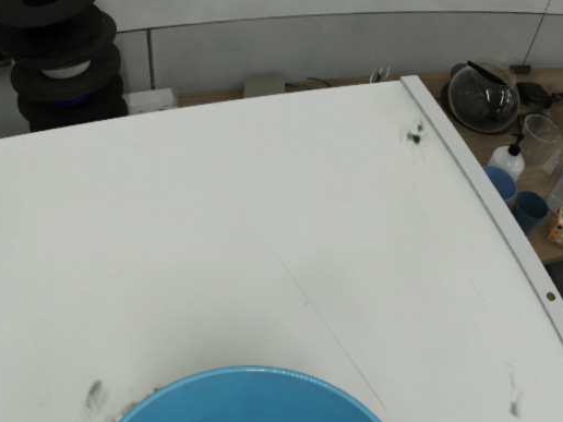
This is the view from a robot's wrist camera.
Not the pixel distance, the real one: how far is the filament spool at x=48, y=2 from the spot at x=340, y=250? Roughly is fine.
approx. 88 centimetres
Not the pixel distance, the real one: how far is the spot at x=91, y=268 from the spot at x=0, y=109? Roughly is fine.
approx. 118 centimetres
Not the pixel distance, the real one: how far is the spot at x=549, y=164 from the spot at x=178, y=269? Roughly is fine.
approx. 131 centimetres
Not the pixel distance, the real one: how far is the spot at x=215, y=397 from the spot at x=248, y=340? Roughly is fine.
approx. 9 centimetres
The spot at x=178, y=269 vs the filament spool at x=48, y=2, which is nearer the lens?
the spot at x=178, y=269
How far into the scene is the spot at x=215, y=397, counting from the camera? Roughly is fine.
approx. 14 centimetres
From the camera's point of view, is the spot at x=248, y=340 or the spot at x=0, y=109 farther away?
the spot at x=0, y=109
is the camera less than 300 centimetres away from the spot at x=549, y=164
yes
